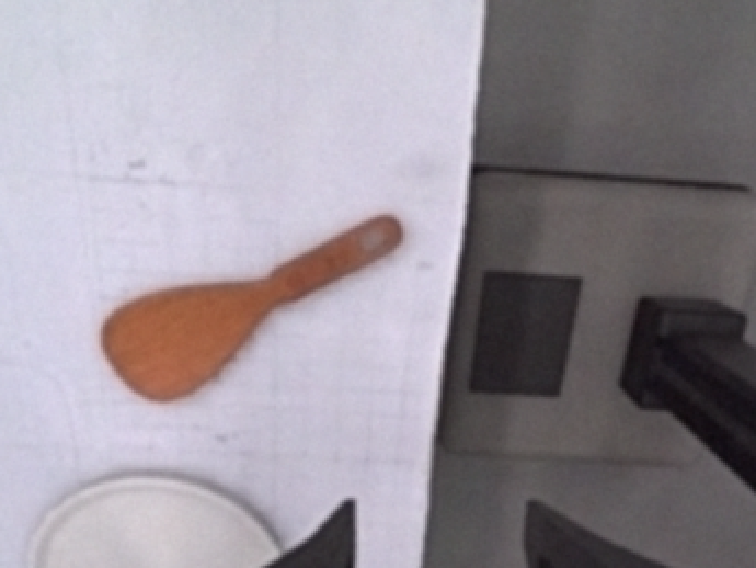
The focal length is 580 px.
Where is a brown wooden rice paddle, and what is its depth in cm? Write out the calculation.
Location: (178, 321)
Edges: (113, 370), (400, 227)
Size in the image = sqrt((400 - 113)**2 + (370 - 227)**2) = 321 px
Physical size ~ 22.2 cm
Distance from the camera = focal length * physical size / size in the image = 580 * 22.2 / 321 = 40.1 cm
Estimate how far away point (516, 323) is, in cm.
88.5
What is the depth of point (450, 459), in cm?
119.8
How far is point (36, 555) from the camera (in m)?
0.453
